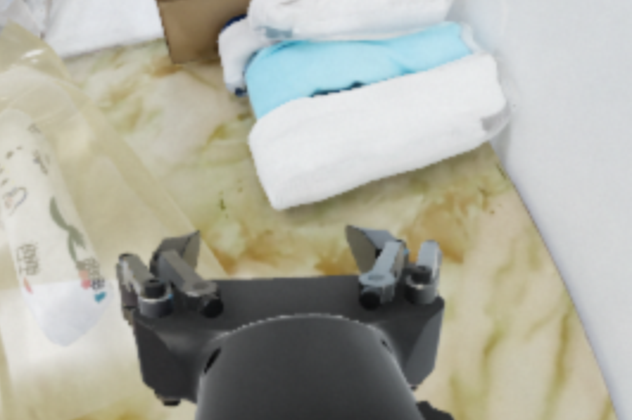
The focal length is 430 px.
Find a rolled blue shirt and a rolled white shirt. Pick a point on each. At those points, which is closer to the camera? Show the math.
Rolled blue shirt: pixel (371, 60), depth ~ 39.7 cm
Rolled white shirt: pixel (338, 141), depth ~ 33.2 cm
Comparison: 33.2 < 39.7
Closer to the camera: rolled white shirt
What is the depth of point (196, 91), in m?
0.478
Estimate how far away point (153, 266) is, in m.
0.154
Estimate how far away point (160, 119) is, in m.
0.453
